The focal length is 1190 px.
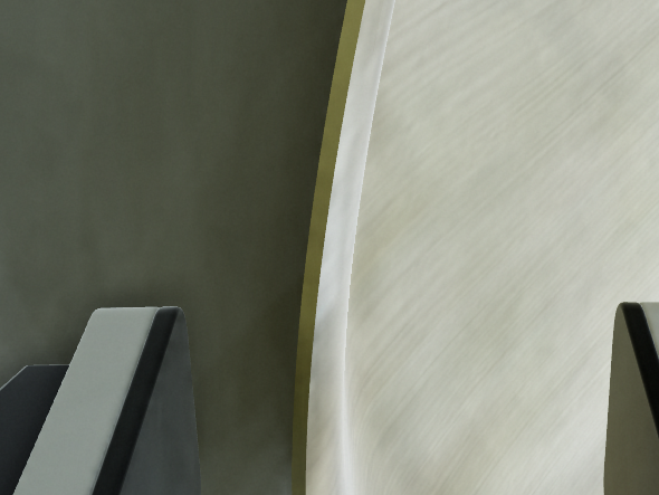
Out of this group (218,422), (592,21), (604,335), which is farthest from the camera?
(604,335)

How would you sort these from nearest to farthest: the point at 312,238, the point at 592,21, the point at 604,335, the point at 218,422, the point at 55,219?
the point at 312,238, the point at 55,219, the point at 218,422, the point at 592,21, the point at 604,335

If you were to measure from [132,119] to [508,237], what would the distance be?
7.1 cm

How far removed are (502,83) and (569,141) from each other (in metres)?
0.029

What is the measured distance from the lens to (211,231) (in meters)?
0.121

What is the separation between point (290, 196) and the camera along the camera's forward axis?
0.425 feet

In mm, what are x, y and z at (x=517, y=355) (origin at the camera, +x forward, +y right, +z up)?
(179, 28, -16)

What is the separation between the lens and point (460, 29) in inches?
5.17

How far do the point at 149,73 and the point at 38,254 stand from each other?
0.73 inches

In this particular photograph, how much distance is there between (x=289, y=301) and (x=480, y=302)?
36 millimetres

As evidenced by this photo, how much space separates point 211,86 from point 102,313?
31 millimetres

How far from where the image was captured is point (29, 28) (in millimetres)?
96

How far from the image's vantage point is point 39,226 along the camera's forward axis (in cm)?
10.3

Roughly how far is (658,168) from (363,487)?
98 millimetres

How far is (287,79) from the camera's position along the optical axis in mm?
123

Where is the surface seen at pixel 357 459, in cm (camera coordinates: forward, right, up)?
(13.3, 0.3, -2.3)

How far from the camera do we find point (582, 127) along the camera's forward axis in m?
0.173

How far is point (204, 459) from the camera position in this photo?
0.437 feet

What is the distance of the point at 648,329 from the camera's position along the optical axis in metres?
0.086

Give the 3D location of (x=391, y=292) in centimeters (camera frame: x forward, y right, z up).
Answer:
(13.7, 0.7, -0.5)

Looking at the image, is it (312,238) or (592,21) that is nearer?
(312,238)

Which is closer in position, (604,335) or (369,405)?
(369,405)

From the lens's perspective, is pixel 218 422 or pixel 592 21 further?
pixel 592 21
